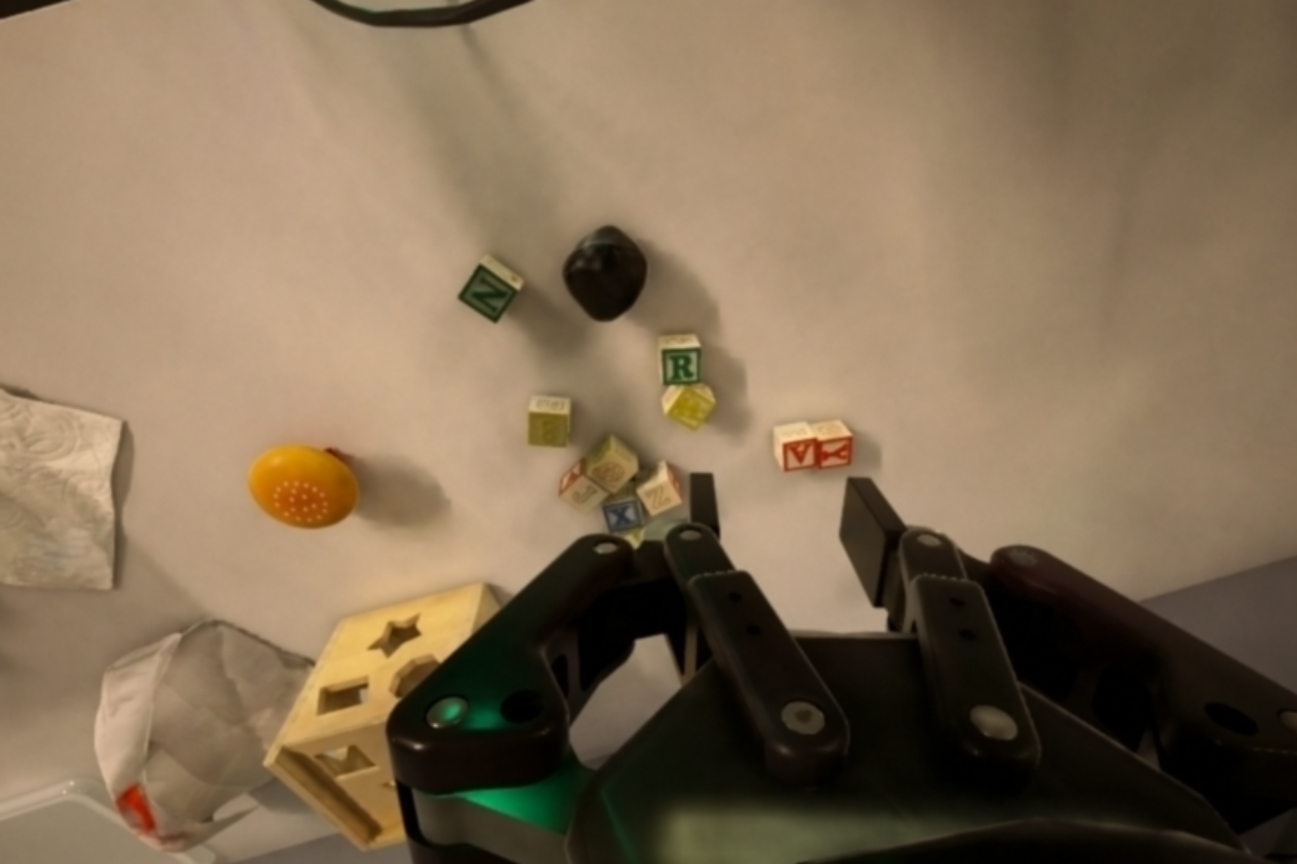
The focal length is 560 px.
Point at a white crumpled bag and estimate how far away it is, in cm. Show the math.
Location: (153, 750)
Endpoints: (146, 843), (226, 624)
Apparent size = √((226 − 146)² + (843 − 624)²) = 233 px
Real size ≈ 22.4 cm
Distance = focal length × real size / apparent size = 560 × 22.4 / 233 = 53.8 cm
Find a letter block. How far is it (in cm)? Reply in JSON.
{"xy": [572, 486], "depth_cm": 46.3}
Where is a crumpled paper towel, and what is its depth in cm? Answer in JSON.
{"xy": [33, 494], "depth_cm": 42.7}
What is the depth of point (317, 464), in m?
0.408
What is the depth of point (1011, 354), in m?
0.498
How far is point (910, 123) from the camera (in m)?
0.393
